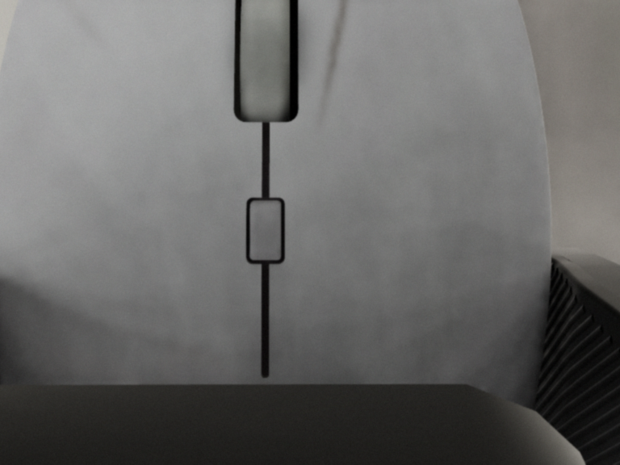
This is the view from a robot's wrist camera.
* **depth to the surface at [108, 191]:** 10 cm
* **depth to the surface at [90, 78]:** 10 cm
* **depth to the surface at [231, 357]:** 9 cm
